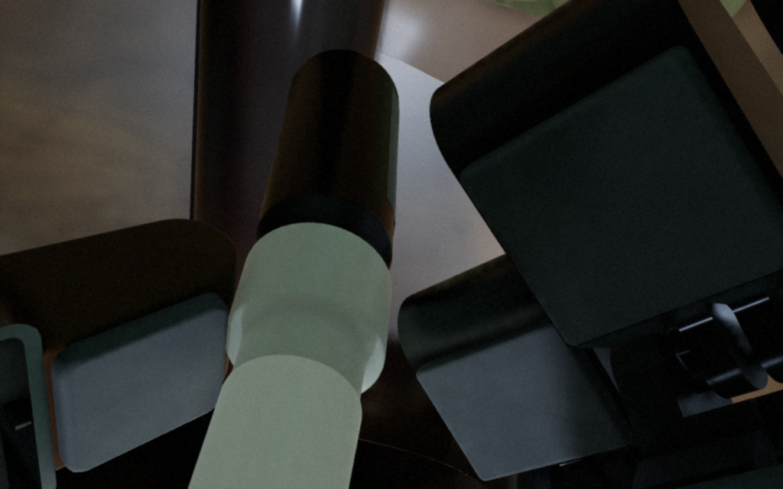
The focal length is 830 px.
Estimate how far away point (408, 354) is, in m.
0.127
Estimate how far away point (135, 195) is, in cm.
35.9
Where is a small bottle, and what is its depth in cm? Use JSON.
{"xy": [314, 302], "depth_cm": 11.3}
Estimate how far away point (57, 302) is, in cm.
10.4
